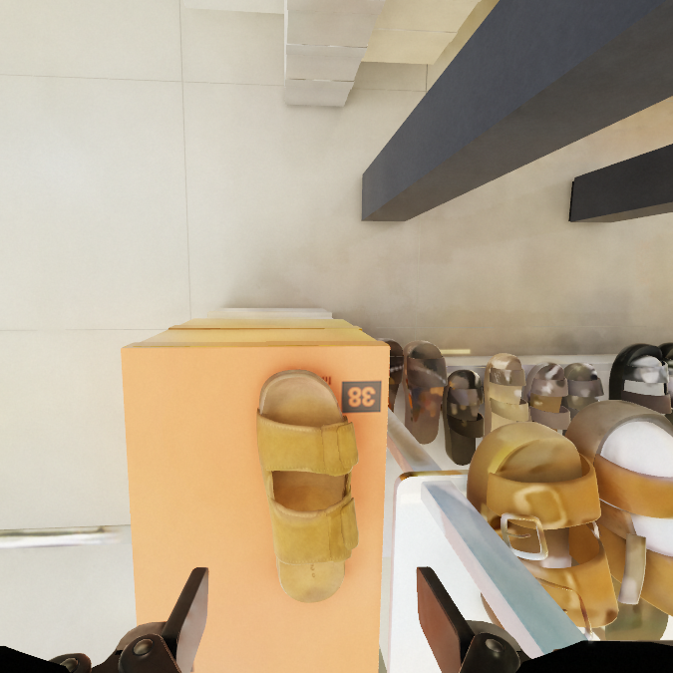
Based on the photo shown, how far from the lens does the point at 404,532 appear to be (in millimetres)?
386

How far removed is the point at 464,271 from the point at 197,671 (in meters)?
0.918

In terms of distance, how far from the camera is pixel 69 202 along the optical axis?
2.292ft

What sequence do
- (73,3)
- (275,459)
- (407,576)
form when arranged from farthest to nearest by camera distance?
(73,3)
(407,576)
(275,459)

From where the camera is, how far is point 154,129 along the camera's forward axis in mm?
708

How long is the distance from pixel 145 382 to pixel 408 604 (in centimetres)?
37.9

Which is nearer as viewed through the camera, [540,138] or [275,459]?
[275,459]

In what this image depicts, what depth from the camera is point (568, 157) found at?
920 mm

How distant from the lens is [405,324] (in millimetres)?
918

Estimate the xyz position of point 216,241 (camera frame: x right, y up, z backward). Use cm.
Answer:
(-31.6, 24.8, -78.3)

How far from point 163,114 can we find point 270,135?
0.853 feet

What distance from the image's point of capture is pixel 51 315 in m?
0.736

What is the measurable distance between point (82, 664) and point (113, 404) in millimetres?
896

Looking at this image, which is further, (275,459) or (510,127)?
(510,127)

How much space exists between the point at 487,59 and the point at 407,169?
0.208 meters

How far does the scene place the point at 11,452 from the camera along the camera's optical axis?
0.775 m

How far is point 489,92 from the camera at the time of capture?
336 millimetres

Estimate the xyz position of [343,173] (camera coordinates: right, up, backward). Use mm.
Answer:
(1, 420, -814)

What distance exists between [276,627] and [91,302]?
0.780m

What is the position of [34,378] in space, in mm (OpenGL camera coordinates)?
(-783, -100, -754)

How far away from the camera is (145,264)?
759 millimetres

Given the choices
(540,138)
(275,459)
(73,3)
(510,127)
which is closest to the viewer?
(275,459)

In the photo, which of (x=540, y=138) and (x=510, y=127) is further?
(x=540, y=138)
